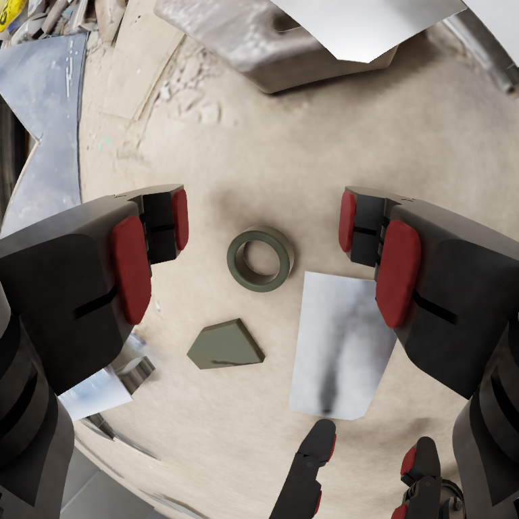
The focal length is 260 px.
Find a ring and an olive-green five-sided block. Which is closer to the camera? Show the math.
Ring: at (246, 280), depth ≈ 21.9 cm
Olive-green five-sided block: at (234, 340), depth ≈ 26.0 cm
Compare the depths: 21.9 < 26.0
Closer to the camera: ring
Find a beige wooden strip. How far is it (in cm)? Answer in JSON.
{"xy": [109, 22], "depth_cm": 16.5}
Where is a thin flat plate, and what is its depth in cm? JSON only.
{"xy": [346, 315], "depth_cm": 22.1}
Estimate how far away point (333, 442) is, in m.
0.225
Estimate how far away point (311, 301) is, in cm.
22.8
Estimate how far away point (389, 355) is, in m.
0.223
